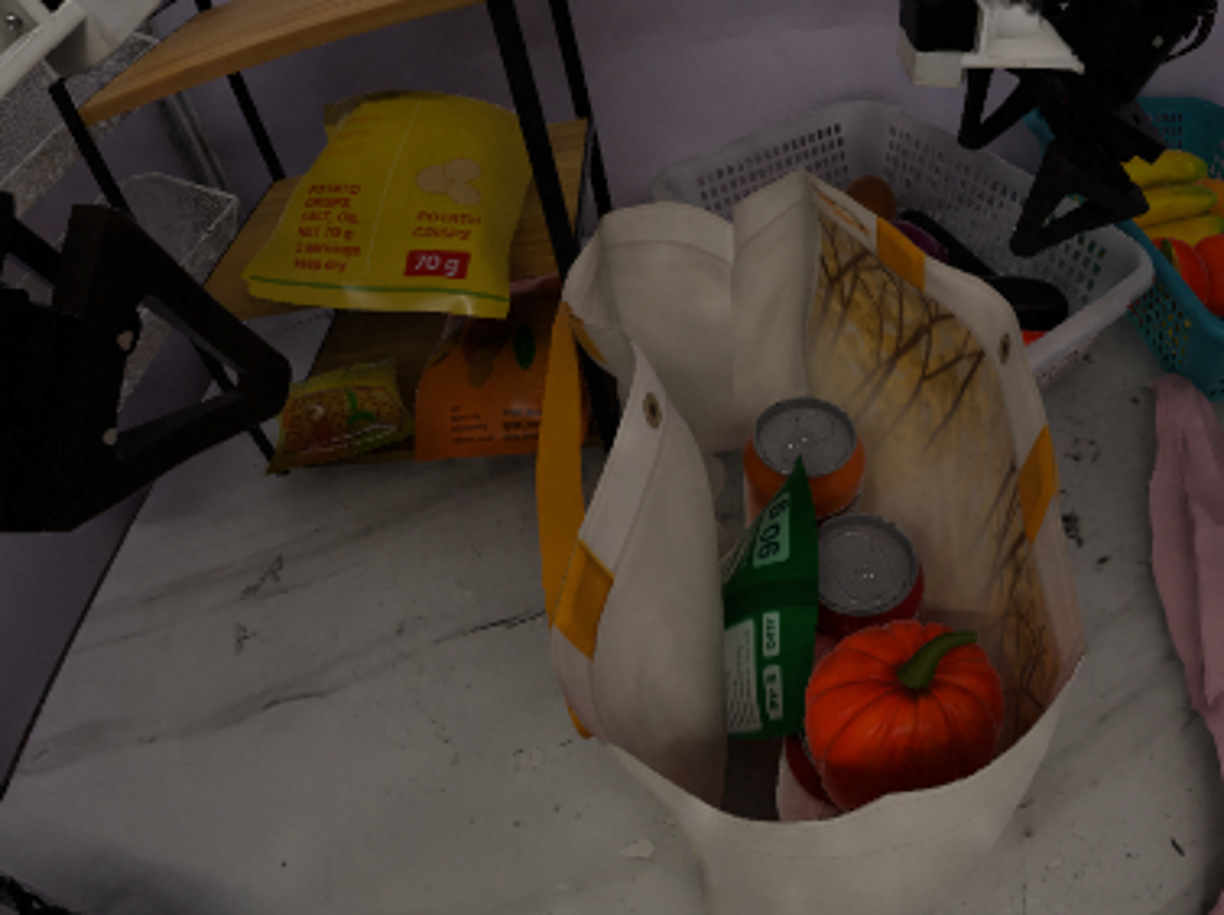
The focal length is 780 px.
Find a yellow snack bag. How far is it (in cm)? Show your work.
Position in the image: (397, 186)
Edges: (292, 193), (522, 209)
Span in pixels = √((522 - 292)² + (209 - 193)²) = 231 px
Physical span ≈ 14.6 cm
Distance from the camera = focal length × physical span / span in pixels = 780 × 14.6 / 231 = 49.3 cm
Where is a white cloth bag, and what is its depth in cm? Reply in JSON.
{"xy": [962, 485], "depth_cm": 31.6}
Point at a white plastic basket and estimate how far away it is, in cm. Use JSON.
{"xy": [858, 150], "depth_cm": 67.3}
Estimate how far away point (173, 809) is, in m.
0.437
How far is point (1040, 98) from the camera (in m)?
0.304
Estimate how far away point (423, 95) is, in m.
0.494
